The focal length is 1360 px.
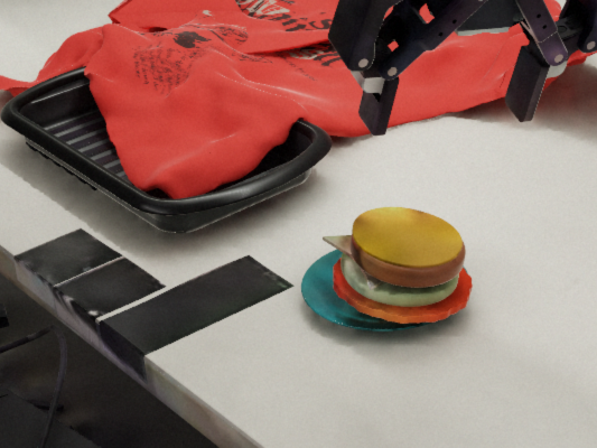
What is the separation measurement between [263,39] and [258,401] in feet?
1.538

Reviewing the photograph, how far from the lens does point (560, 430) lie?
69.6 cm

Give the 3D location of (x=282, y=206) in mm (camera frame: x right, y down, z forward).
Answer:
(-11, -12, 915)

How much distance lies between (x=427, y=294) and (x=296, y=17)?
486 millimetres

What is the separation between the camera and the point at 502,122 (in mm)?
1004

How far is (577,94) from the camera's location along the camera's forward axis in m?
1.038

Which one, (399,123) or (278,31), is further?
(278,31)

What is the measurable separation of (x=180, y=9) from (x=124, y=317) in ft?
1.491

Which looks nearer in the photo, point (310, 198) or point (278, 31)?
point (310, 198)

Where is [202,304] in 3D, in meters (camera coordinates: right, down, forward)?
(-0.058, 0.048, 0.818)

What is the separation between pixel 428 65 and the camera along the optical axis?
42.05 inches

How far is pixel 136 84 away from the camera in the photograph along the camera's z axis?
1.027 m

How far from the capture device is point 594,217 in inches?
34.57

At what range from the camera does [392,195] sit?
3.016 feet

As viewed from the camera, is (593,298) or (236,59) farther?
(236,59)

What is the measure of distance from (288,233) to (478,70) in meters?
0.262

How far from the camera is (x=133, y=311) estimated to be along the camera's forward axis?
815mm
